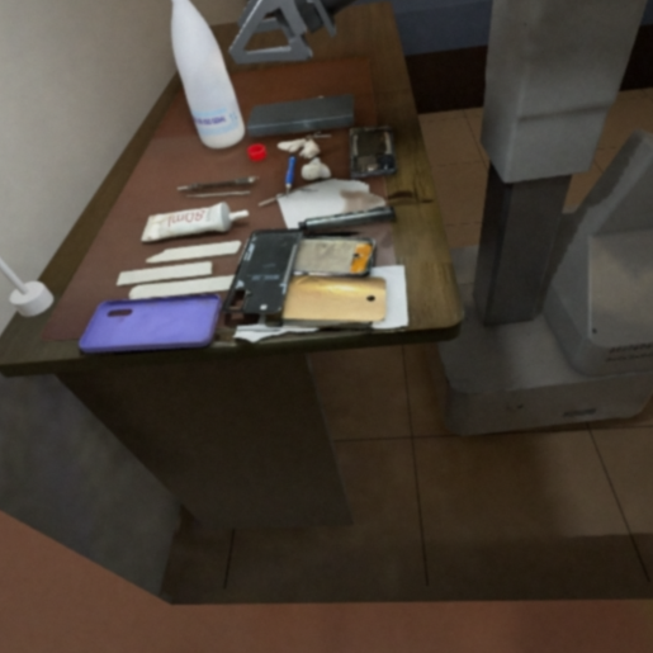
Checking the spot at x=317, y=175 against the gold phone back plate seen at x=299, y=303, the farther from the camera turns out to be the spot at x=317, y=175.
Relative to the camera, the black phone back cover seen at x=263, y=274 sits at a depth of 57.6 cm.
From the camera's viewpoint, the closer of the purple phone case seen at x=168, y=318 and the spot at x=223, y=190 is the purple phone case seen at x=168, y=318.
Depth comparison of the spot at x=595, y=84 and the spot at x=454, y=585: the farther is the spot at x=454, y=585.
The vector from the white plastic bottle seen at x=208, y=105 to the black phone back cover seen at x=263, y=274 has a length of 39.9 cm.
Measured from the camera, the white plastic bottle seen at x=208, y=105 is 78.7 cm away.
